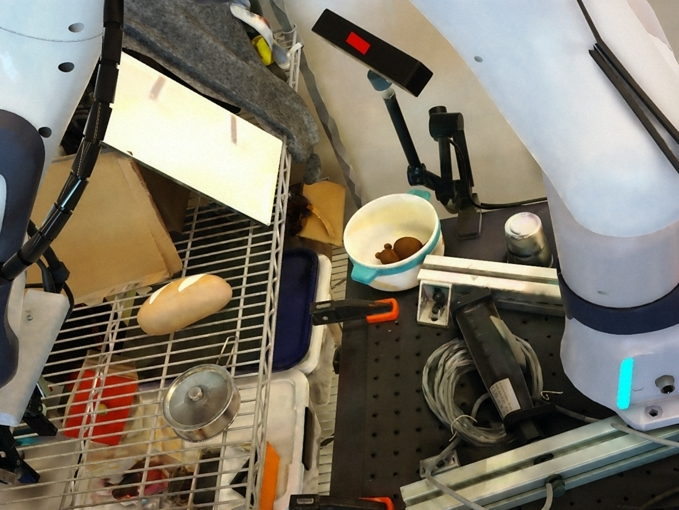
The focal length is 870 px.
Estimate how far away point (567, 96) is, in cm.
56.2
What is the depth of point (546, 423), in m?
0.902
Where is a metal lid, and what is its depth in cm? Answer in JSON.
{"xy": [206, 386], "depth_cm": 111.0}
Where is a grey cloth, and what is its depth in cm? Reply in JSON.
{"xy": [193, 56], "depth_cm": 137.8}
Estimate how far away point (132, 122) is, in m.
1.271
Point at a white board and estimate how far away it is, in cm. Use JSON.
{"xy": [160, 119], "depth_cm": 131.1}
